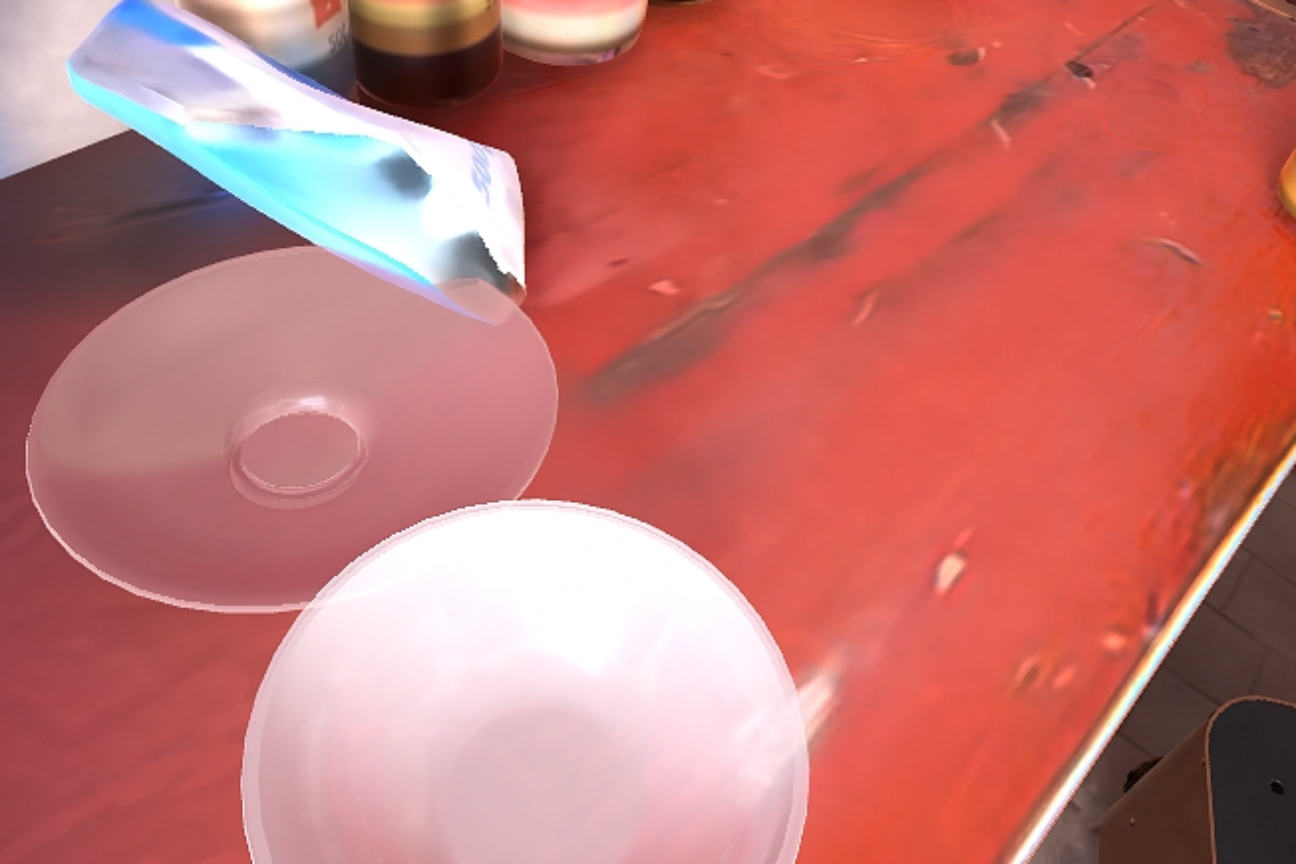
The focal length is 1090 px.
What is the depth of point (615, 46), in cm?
53.4
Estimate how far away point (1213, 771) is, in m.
0.893
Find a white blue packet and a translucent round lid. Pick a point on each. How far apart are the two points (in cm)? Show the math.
White blue packet: pixel (217, 96), depth: about 33.8 cm
Translucent round lid: pixel (273, 380), depth: about 36.8 cm
Gap across the image: about 8.9 cm
Depth gap = 36.8 - 33.8 = 3.0 cm
Straight-line distance = sqrt(gap across the image^2 + depth gap^2) = sqrt(8.9^2 + 3.0^2) = 9.4 cm
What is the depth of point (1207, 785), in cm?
88.4
